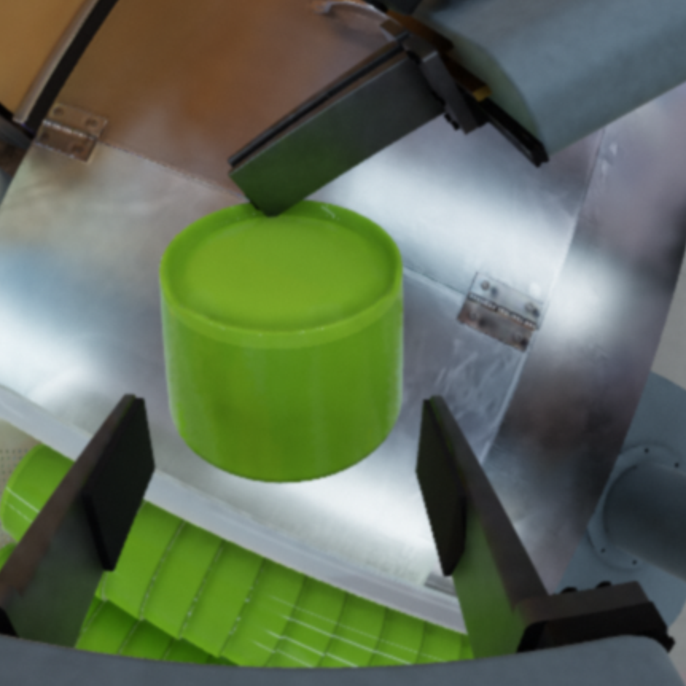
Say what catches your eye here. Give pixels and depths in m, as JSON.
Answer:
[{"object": "green cup", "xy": [268, 327], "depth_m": 0.182}]

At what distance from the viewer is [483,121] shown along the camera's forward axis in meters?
0.196

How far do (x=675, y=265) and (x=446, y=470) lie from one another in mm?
501

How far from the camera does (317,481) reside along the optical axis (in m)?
0.389

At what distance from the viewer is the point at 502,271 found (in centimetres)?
40.1

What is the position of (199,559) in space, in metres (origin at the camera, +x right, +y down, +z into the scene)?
(-0.105, 0.161, 0.377)

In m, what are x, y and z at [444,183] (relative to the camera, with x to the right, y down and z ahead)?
(0.078, -0.121, 0.403)

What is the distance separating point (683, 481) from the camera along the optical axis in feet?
2.560

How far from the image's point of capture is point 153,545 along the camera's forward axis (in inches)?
14.66

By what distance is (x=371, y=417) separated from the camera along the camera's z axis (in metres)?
0.214

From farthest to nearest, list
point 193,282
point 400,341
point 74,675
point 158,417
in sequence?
point 158,417 > point 400,341 > point 193,282 > point 74,675

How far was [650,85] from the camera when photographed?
144mm

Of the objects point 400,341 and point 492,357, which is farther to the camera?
point 492,357

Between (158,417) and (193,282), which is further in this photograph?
(158,417)

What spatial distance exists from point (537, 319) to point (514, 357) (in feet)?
0.110

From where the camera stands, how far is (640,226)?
0.505 meters

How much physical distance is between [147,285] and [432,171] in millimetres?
233

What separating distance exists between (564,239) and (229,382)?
0.319m
